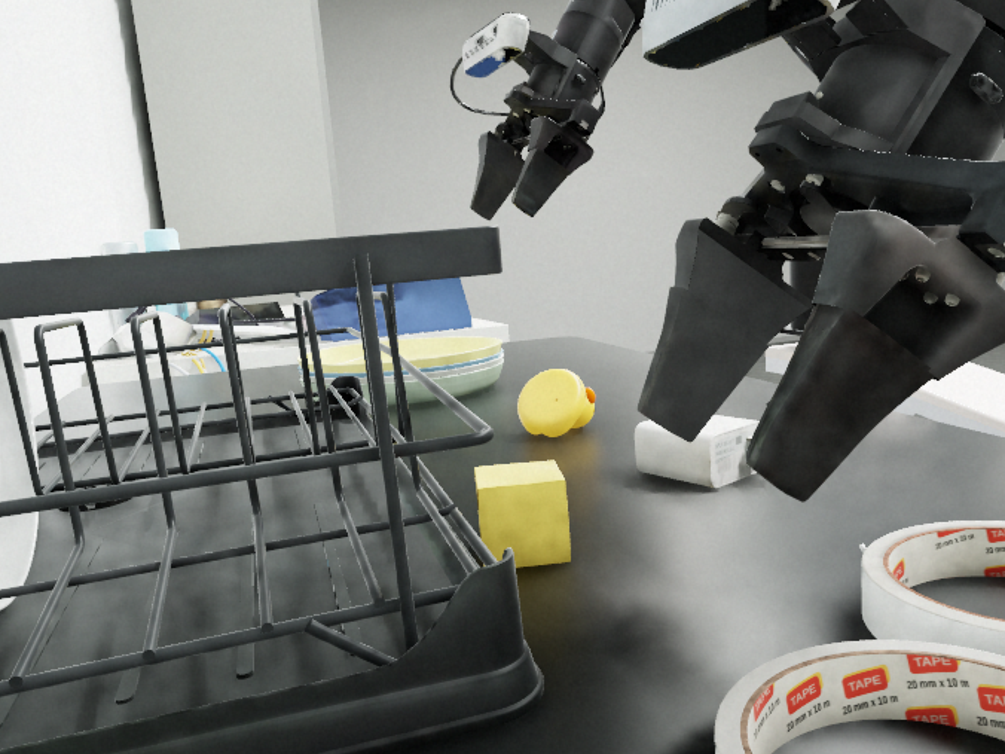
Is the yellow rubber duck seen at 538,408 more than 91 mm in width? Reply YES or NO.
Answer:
NO.
